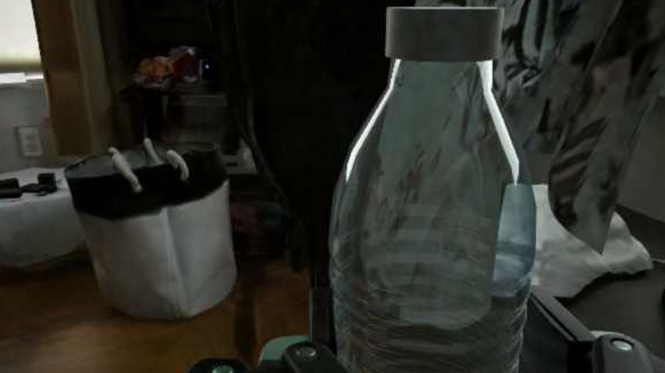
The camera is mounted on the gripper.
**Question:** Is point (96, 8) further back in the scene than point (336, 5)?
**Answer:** yep

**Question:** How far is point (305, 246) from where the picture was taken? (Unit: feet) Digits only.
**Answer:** 1.9

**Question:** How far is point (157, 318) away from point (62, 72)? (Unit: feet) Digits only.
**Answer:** 3.0

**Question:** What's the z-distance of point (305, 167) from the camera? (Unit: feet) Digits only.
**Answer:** 1.8

